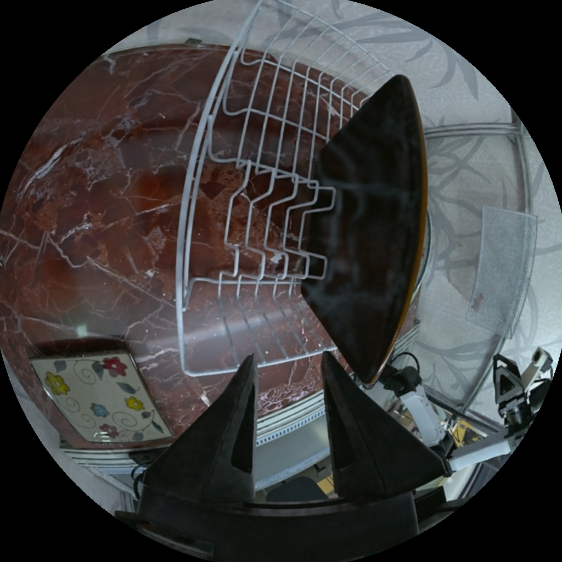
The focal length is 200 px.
Q: Would the jaws have to travel up or down in the wrist-cam image to be aimed directly at the black tray @ column 385, row 145?
A: Shift up, then it points at the black tray @ column 385, row 145.
Q: Would the jaws have to travel up or down in the wrist-cam image to be aimed directly at pixel column 315, row 178?
A: Shift up, then it points at pixel column 315, row 178.
Q: Would the jaws have to travel up or down in the wrist-cam image to be aimed directly at the white wire dish rack @ column 208, row 138?
A: Shift up, then it points at the white wire dish rack @ column 208, row 138.
Q: Would the jaws have to travel up or down in the wrist-cam image to be aimed directly at pixel column 242, row 72?
A: Shift up, then it points at pixel column 242, row 72.
Q: Would the jaws have to travel up or down in the wrist-cam image to be aimed directly at pixel column 240, row 214?
A: Shift up, then it points at pixel column 240, row 214.
Q: How far ahead of your fingertips is the black tray @ column 385, row 145, counting only the way the gripper faces?
A: Roughly 7.2 centimetres.
